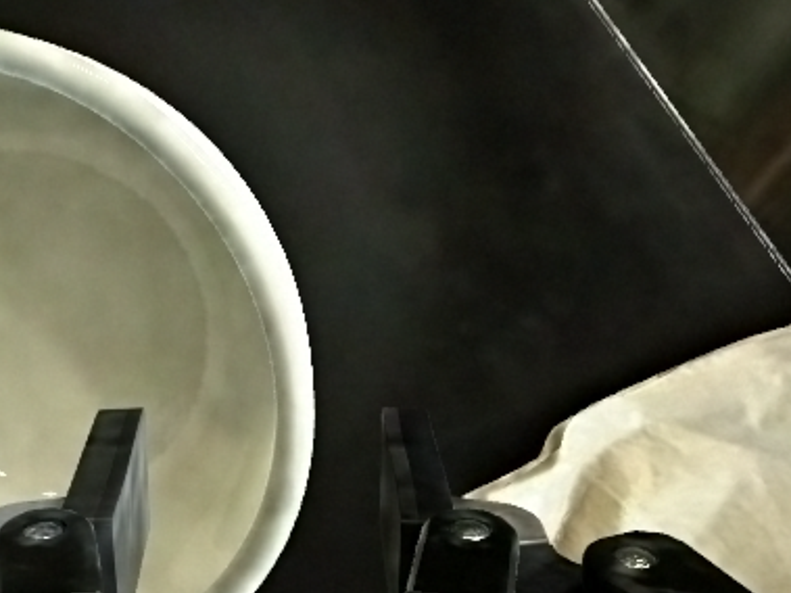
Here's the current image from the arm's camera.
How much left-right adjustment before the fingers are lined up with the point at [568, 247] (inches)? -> Something like 2.5 in right.
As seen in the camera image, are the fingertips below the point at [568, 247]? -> Yes.
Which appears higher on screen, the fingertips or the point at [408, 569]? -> The fingertips are higher in the image.
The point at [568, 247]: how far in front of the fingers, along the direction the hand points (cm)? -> About 7.0 cm, forward only.
